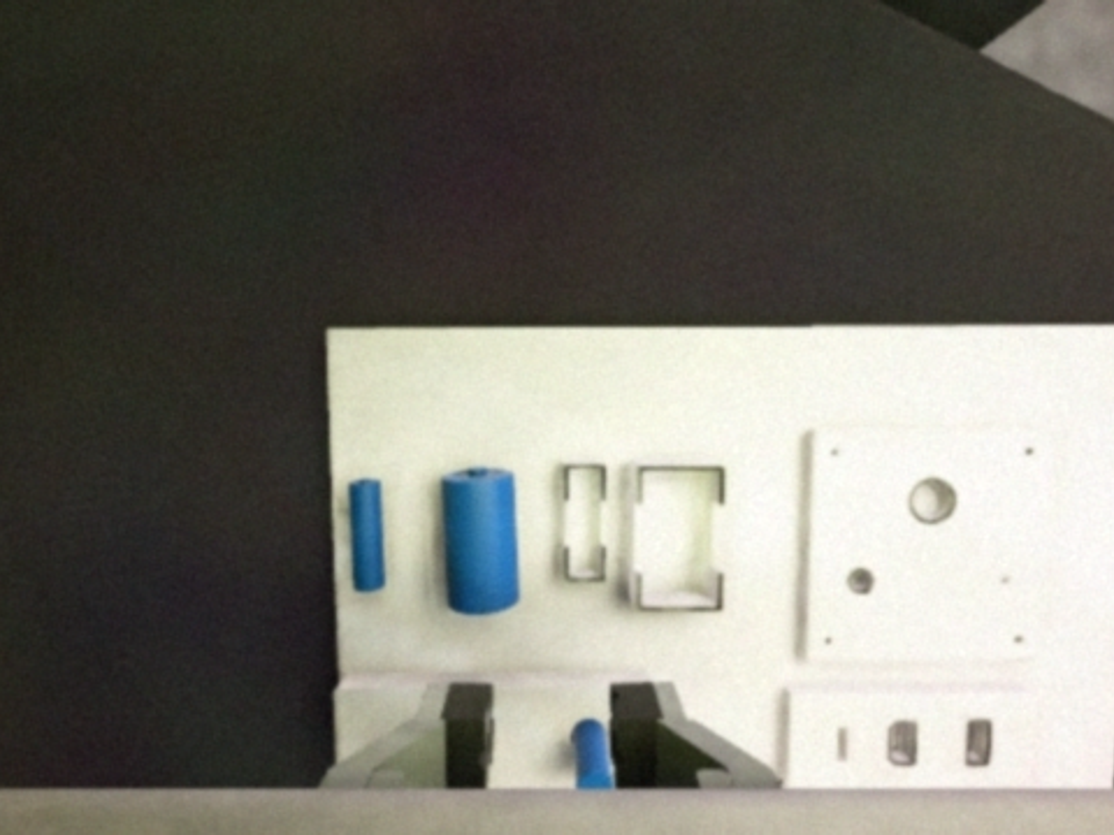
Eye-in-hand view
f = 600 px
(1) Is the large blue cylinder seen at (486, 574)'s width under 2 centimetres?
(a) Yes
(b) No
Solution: b
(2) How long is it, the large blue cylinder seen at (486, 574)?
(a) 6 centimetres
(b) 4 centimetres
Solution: a
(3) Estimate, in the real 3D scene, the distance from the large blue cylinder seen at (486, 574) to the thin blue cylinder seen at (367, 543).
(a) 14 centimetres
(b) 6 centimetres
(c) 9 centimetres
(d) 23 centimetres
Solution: b
